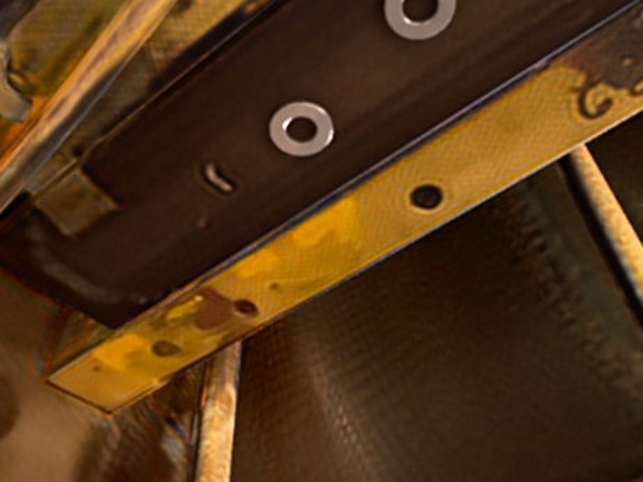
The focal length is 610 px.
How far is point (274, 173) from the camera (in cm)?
24.3
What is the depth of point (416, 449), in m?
0.291
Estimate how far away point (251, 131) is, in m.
0.229
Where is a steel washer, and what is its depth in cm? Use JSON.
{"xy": [322, 124], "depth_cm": 22.5}
